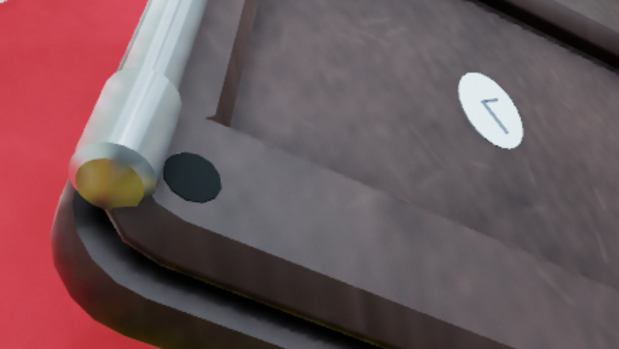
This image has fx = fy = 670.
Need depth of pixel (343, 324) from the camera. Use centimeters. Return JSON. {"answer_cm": 4.0}
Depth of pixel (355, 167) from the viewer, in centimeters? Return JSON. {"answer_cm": 5.3}
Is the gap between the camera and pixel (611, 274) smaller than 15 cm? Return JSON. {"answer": true}
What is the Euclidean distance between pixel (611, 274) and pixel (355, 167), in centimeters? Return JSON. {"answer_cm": 2.5}
